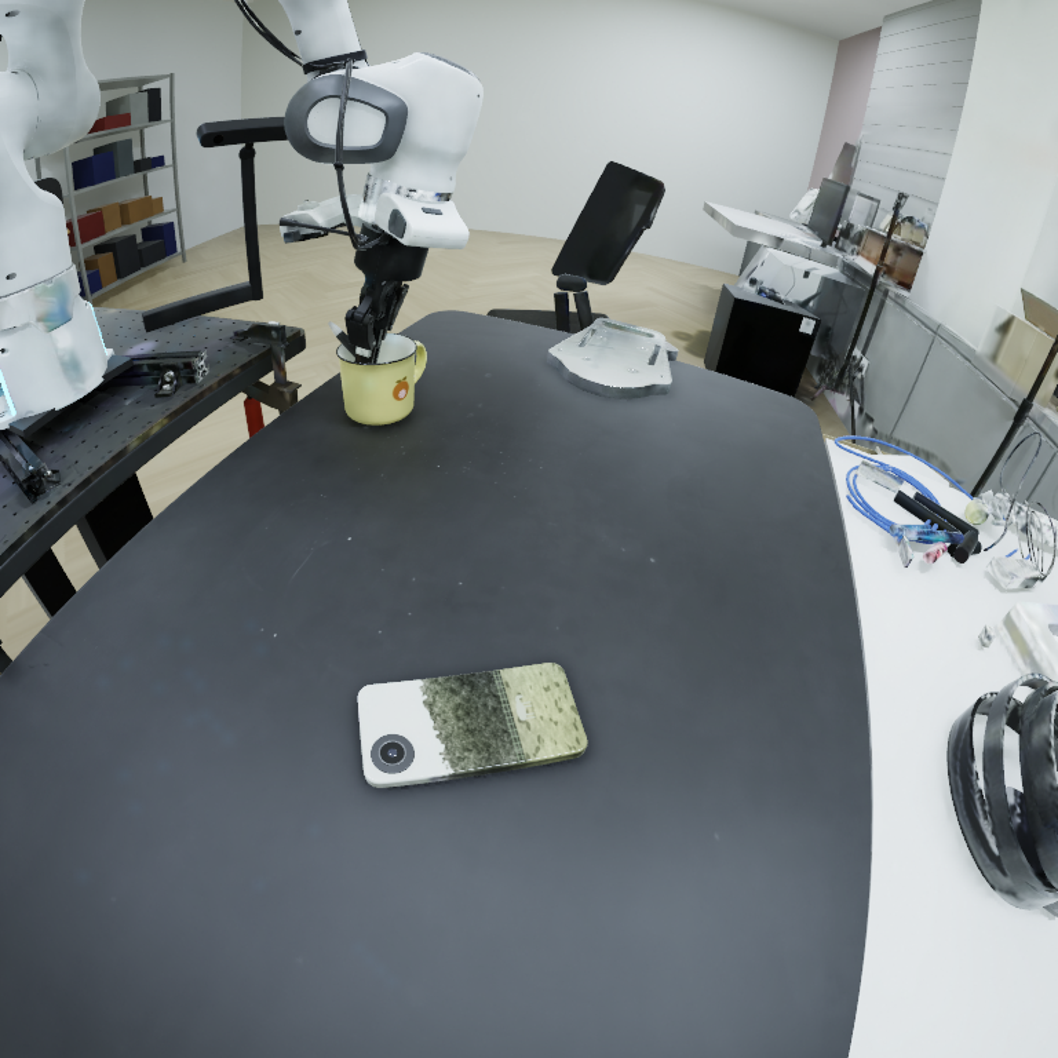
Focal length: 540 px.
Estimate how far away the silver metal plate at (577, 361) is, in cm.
83.1
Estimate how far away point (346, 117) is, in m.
0.36
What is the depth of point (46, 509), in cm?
37.3
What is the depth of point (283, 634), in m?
0.39
